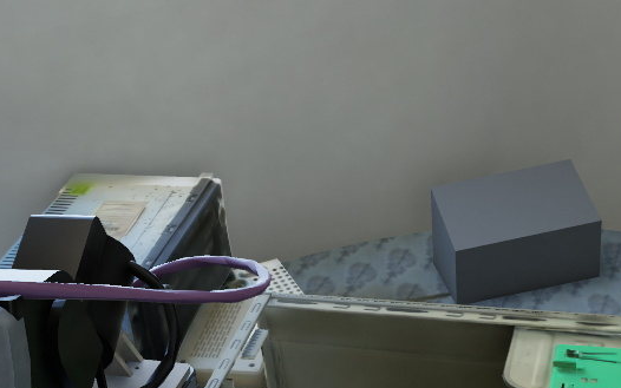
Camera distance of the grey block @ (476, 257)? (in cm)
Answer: 118
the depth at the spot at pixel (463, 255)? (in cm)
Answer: 118
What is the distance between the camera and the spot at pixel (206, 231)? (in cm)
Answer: 113
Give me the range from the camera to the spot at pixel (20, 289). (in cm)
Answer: 50
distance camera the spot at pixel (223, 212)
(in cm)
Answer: 118
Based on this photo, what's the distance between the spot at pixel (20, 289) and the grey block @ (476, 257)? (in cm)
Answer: 74
